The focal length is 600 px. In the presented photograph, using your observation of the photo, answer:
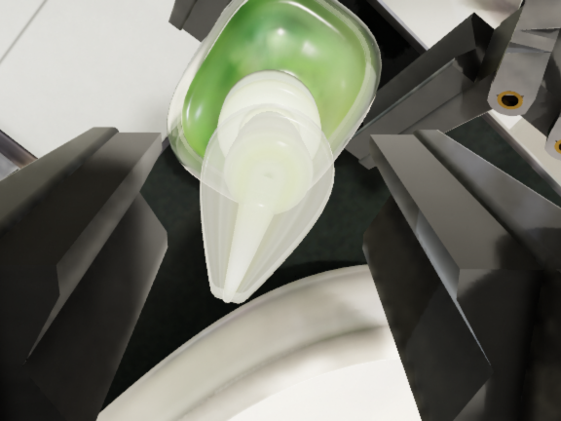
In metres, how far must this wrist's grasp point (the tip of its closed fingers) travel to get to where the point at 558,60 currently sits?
0.091

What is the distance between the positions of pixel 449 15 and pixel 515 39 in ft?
2.945

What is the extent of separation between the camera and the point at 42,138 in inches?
40.07

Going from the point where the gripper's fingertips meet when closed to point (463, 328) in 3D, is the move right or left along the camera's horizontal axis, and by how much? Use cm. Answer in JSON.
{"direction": "right", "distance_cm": 2.3}

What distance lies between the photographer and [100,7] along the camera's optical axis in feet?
3.106

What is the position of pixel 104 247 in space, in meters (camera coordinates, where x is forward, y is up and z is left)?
(0.085, -0.005, 0.025)

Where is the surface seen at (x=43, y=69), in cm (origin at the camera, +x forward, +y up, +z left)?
(97.8, 23.0, 38.7)

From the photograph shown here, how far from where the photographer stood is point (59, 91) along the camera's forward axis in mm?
991

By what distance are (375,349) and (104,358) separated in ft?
0.318

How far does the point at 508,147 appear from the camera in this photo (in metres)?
0.274

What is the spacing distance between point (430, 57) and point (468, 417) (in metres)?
0.136

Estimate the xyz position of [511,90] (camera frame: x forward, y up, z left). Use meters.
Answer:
(0.144, 0.029, -0.055)

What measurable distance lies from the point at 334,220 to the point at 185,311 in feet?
0.287

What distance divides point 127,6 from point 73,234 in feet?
3.181

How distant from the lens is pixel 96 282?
0.078 metres

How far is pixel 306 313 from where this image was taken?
18.4 cm

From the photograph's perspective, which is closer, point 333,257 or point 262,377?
point 262,377

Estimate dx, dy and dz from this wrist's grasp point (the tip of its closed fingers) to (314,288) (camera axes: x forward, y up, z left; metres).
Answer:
(0.097, -0.030, -0.014)

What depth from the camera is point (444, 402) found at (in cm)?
6.2

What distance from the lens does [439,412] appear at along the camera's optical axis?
0.062m

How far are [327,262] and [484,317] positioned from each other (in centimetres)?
23.8

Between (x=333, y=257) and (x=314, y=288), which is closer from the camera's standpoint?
(x=314, y=288)

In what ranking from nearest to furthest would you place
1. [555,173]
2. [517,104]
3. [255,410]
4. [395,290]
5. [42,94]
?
[395,290] → [517,104] → [255,410] → [555,173] → [42,94]

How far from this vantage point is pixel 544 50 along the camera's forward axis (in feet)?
0.432

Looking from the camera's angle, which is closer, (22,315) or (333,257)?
(22,315)

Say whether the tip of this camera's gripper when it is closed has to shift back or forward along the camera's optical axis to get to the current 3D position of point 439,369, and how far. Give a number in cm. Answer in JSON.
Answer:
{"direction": "back", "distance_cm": 4.2}

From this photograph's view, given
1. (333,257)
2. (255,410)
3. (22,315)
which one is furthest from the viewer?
(333,257)
